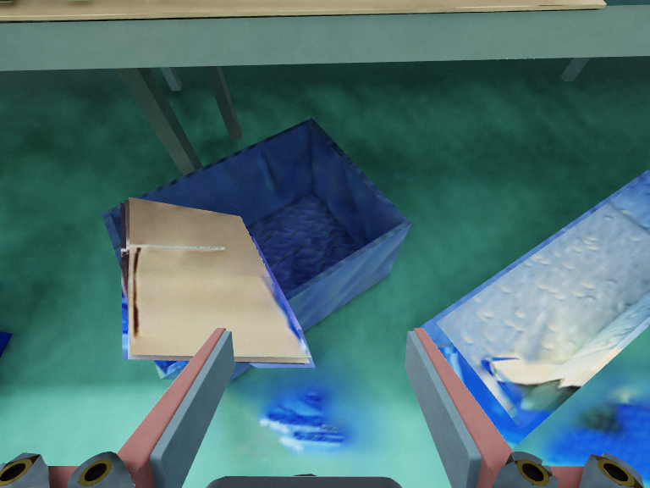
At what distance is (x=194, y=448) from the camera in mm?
94

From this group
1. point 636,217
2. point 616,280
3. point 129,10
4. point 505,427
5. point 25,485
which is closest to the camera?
point 25,485

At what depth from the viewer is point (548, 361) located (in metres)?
0.769

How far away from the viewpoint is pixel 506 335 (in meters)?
0.799

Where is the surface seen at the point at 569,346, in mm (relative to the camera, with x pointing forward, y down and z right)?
(786, 271, 649)

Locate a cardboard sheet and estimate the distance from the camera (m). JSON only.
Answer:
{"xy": [197, 286], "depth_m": 0.391}

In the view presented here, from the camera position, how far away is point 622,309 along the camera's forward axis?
0.831m

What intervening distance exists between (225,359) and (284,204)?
896 mm

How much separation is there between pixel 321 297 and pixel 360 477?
2.099 feet

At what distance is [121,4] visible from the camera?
0.192 meters

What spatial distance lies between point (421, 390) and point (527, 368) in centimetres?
85.2

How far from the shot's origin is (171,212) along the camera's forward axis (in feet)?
1.436

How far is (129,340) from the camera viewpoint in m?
0.360

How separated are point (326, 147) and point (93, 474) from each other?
0.765 metres

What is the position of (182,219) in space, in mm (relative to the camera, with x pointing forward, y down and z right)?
(433, -35, -209)

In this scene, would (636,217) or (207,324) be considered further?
(636,217)

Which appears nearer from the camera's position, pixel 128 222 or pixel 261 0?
pixel 261 0

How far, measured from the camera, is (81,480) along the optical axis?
0.064m
